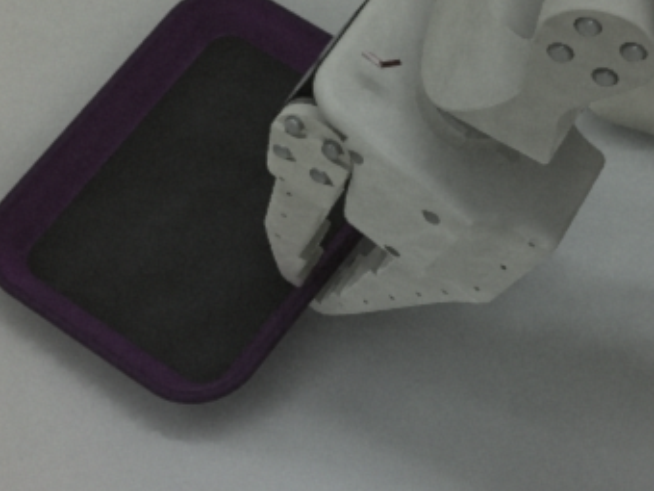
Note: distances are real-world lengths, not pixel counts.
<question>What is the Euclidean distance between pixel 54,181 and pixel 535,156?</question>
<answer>about 17.7 cm</answer>
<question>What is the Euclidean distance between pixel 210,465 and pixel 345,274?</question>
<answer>about 6.0 cm</answer>
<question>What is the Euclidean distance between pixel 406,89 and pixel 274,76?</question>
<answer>about 12.3 cm</answer>
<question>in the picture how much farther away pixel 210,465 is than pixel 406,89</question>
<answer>about 7.7 cm</answer>
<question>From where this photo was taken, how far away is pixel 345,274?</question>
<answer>about 49.2 cm</answer>
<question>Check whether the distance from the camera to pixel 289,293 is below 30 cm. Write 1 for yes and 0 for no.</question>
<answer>0</answer>
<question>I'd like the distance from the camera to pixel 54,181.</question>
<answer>about 52.5 cm</answer>
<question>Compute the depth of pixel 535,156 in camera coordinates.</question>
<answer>about 39.0 cm</answer>
